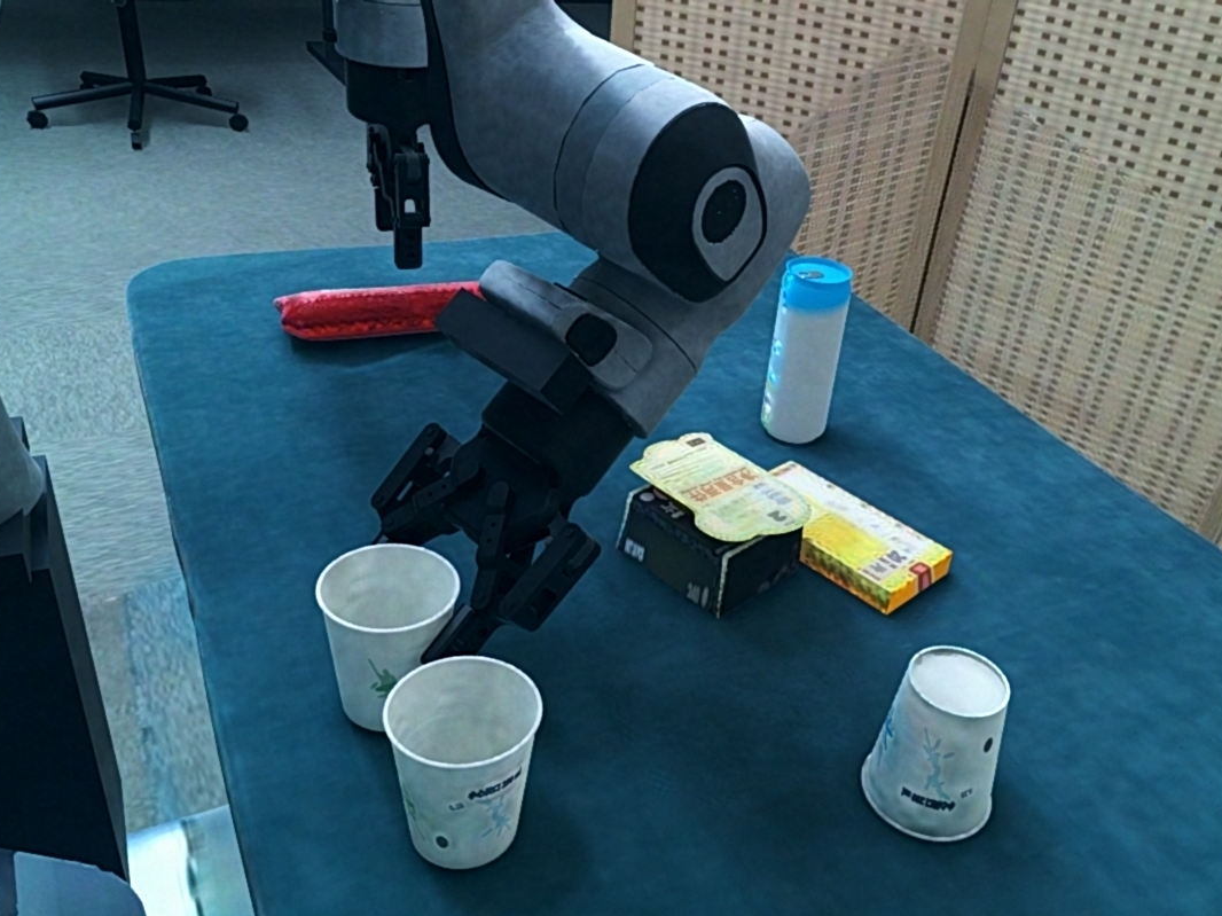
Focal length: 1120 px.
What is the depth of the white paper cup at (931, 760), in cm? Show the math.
Physical size ≈ 10.1 cm
Edges: (919, 837), (949, 646)
Apparent size = sqrt((949 - 919)^2 + (837 - 646)^2) = 193 px
Distance from the camera = focal length * physical size / apparent size = 1120 * 10.1 / 193 = 58.6 cm
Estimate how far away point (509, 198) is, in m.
0.586
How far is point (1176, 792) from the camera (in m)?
0.638
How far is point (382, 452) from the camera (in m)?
0.845
